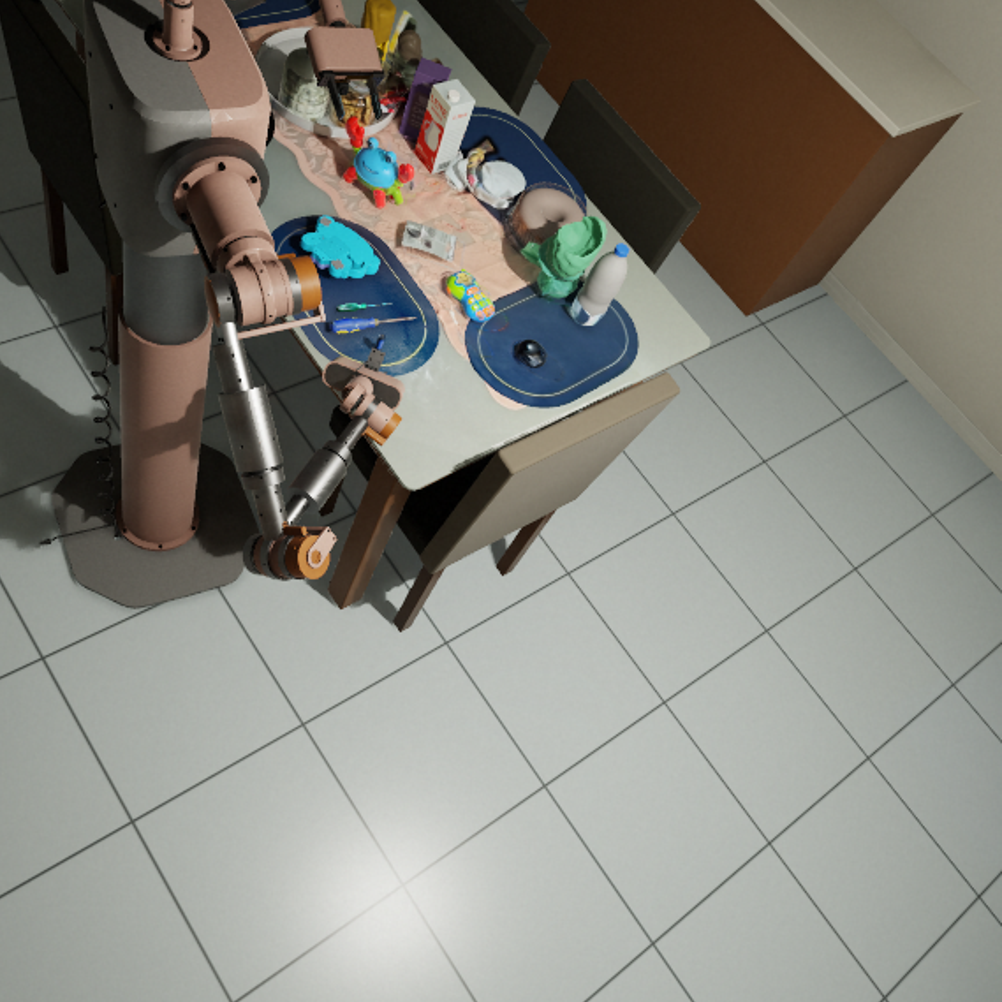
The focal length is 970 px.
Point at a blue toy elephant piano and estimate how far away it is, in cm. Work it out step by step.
Location: (354, 257)
Endpoints: (315, 231), (367, 274)
Size in the image = sqrt((367 - 315)^2 + (274 - 231)^2) = 67 px
Physical size: about 14.7 cm
Distance = focal length * physical size / size in the image = 970 * 14.7 / 67 = 212.8 cm
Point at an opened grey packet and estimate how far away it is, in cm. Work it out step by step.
Location: (439, 245)
Endpoints: (403, 234), (454, 251)
Size in the image = sqrt((454 - 403)^2 + (251 - 234)^2) = 54 px
Physical size: about 12.0 cm
Distance = focal length * physical size / size in the image = 970 * 12.0 / 54 = 215.6 cm
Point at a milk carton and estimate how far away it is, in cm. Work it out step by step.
Location: (442, 143)
Endpoints: (428, 170), (458, 81)
Size in the image = sqrt((458 - 428)^2 + (170 - 81)^2) = 94 px
Physical size: about 21.0 cm
Distance = focal length * physical size / size in the image = 970 * 21.0 / 94 = 216.7 cm
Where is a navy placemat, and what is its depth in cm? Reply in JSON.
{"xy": [511, 321], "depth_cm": 216.7}
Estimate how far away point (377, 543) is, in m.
2.295
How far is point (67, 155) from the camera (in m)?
2.237
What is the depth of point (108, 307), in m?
2.573
